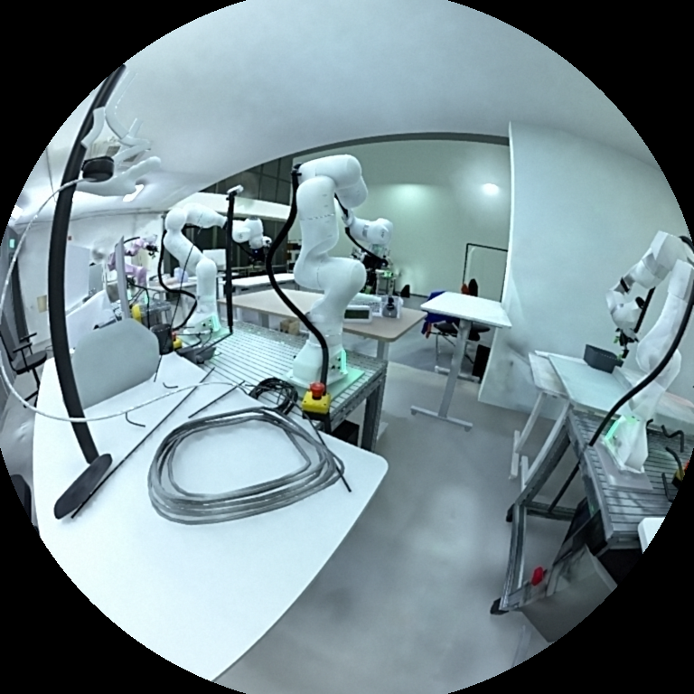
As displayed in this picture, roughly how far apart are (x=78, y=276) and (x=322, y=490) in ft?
4.523

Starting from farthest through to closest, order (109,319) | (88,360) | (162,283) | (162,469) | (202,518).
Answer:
(162,283) → (109,319) → (88,360) → (162,469) → (202,518)

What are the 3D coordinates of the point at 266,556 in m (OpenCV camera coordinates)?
(-0.105, 0.272, 0.231)

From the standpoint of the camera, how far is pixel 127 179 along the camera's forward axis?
0.997ft

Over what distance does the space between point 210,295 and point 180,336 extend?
29.4 cm

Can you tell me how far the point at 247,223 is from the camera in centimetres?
118.9

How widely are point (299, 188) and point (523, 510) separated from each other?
5.375 feet

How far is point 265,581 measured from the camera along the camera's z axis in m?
0.196

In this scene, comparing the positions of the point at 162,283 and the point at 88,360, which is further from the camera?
the point at 162,283

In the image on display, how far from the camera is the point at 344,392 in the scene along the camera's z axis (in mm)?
808

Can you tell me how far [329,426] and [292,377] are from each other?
23.8 centimetres

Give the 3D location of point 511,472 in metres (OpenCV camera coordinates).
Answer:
(1.043, 0.792, 1.194)

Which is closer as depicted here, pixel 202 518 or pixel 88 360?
pixel 202 518

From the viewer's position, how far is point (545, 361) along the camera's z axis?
4.271 feet

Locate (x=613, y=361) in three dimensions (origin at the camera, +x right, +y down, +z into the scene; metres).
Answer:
(1.572, 0.083, 0.861)

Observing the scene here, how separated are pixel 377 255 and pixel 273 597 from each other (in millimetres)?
1141

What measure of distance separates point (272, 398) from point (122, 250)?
77.6cm

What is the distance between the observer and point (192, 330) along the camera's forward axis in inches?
44.82

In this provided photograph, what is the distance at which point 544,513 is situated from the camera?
2.581 feet

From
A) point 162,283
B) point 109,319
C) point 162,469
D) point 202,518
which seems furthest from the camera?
point 162,283

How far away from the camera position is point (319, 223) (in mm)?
625

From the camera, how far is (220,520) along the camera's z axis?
0.266 m

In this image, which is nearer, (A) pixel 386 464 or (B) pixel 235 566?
(B) pixel 235 566
